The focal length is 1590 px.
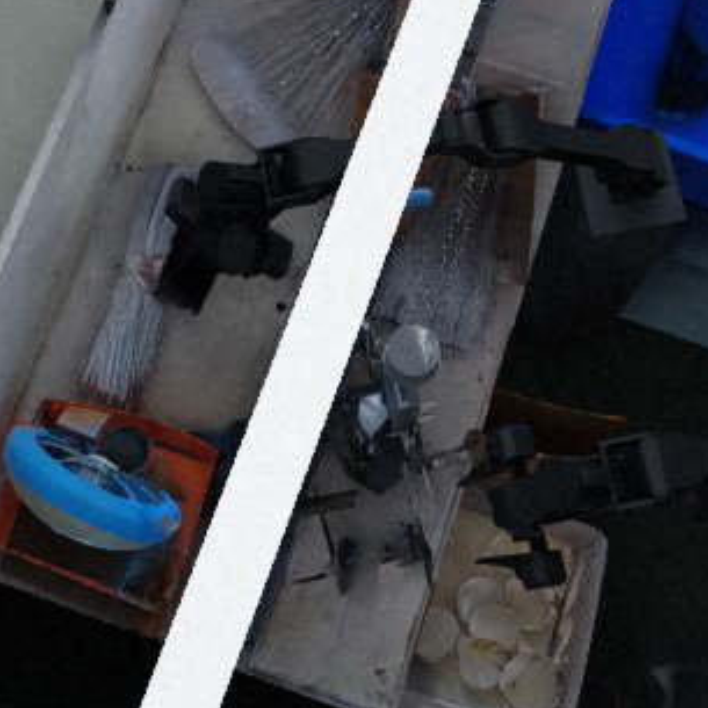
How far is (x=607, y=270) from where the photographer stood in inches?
97.31

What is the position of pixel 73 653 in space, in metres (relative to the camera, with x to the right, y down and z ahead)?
(-0.484, 0.513, 2.776)

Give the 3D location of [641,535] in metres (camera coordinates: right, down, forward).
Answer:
(0.510, 0.319, 2.846)

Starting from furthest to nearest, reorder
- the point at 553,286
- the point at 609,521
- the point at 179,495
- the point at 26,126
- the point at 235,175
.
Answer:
the point at 609,521 → the point at 553,286 → the point at 26,126 → the point at 179,495 → the point at 235,175

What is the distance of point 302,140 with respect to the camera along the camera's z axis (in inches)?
77.04

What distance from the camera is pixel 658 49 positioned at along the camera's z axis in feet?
9.07

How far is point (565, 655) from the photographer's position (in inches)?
92.98

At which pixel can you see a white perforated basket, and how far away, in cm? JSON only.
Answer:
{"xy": [569, 630], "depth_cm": 238.2}

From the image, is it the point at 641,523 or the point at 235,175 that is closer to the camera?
the point at 235,175

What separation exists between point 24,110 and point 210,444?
0.57 metres

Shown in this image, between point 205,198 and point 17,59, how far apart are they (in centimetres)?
51.4

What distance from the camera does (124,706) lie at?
2.76m

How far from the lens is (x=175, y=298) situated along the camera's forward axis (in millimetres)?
2119

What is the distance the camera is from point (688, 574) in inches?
111.52

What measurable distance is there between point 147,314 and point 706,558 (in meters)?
1.20

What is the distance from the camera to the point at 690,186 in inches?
103.40

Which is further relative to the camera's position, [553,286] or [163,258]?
[553,286]

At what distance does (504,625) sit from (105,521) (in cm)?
70.0
